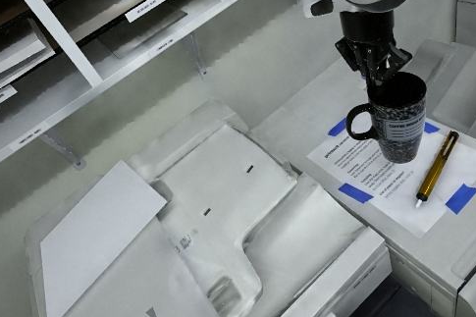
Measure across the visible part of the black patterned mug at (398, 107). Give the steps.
Actual size ≈ 13.0 cm
Edge pixels: (377, 142), (418, 76)
Apparent size = sqrt((418 - 377)^2 + (142 - 76)^2) = 78 px
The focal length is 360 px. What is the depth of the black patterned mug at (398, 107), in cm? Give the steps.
Distance from the camera = focal length * actual size / apparent size = 360 * 13.0 / 78 = 60.0 cm
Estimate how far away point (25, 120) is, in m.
0.56
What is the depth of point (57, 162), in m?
0.90
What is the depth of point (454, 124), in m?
0.84
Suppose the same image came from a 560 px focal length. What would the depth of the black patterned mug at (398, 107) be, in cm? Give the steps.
Distance from the camera = focal length * actual size / apparent size = 560 * 13.0 / 78 = 93.3 cm
